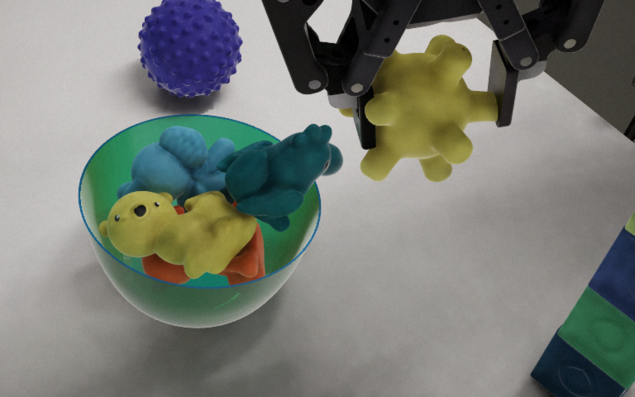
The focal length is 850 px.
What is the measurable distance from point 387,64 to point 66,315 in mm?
294

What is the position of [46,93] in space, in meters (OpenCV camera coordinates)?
(-0.223, -0.087, 0.702)

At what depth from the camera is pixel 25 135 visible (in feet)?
2.18

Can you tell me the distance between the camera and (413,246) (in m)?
0.65

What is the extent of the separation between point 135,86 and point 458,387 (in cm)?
36.9

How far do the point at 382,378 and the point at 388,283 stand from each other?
0.08 metres

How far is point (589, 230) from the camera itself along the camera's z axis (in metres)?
0.70

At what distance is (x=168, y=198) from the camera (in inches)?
22.14

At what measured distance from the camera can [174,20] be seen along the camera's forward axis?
66.8 cm

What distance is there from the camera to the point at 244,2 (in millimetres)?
841

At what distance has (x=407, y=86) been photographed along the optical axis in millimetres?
375

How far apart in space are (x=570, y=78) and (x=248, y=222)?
1590 mm

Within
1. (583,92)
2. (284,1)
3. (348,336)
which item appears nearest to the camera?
(284,1)

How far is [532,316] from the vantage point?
2.045ft

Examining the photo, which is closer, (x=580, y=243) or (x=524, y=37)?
(x=524, y=37)

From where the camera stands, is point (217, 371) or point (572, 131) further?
point (572, 131)

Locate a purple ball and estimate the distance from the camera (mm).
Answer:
[170, 35], 668 mm

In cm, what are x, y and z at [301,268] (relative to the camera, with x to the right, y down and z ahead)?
(-1.2, 5.1, 61.8)

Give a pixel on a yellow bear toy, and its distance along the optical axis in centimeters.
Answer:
[175,241], 52.5 centimeters

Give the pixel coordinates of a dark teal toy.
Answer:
[298, 161]
